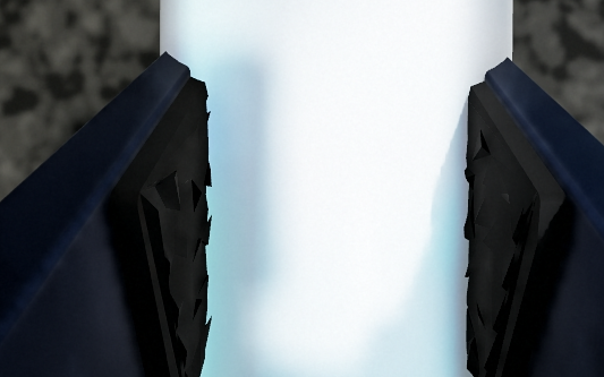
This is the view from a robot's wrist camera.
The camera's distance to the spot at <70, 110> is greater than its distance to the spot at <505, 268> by 8.1cm.
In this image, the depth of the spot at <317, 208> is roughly 5.5cm.
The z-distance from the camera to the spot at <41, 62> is 12.6cm.
